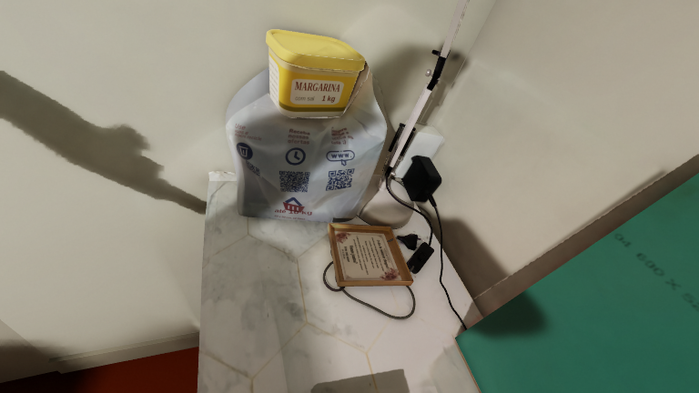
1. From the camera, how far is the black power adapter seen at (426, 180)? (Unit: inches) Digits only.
22.4
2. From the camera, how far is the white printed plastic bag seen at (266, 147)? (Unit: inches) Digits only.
14.9
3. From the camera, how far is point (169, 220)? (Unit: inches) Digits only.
23.9
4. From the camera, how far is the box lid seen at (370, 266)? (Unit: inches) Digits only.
19.5
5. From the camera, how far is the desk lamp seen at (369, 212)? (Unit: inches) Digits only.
22.6
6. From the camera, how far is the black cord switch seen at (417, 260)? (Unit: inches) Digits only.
20.7
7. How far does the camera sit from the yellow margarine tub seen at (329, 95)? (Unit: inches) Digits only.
16.1
